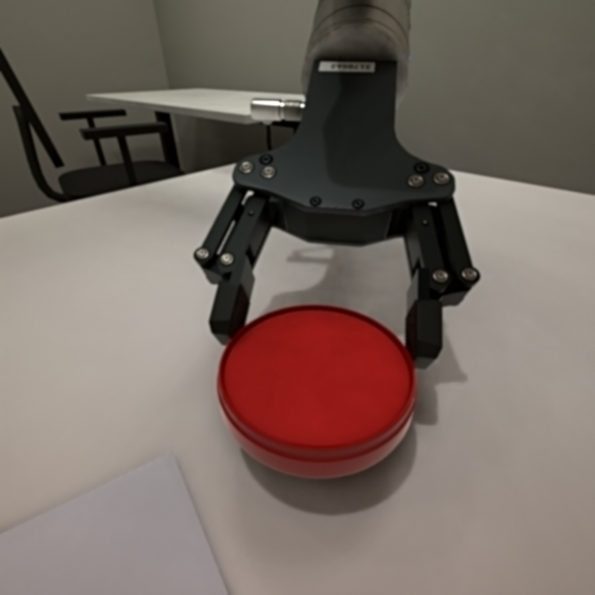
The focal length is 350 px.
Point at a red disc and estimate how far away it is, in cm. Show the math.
Position in the image: (287, 415)
Opposite edges: (217, 391), (417, 391)
Size in pixels = 417 - 217 = 200 px
Real size: about 5.9 cm
Distance = focal length * real size / size in pixels = 350 * 5.9 / 200 = 10.3 cm
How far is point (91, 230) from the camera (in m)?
0.291
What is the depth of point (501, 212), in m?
0.320
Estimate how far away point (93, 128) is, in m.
1.094
